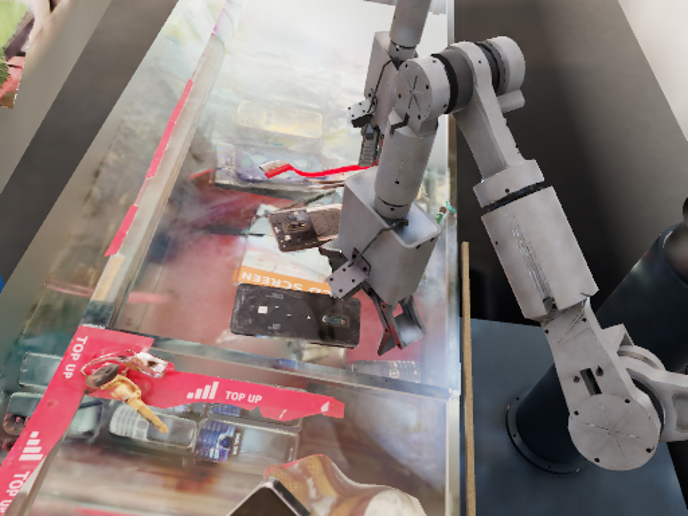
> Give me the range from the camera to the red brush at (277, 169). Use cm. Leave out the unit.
92.4
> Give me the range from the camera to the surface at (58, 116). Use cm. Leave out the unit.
204.9
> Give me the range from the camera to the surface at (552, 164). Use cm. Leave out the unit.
228.8
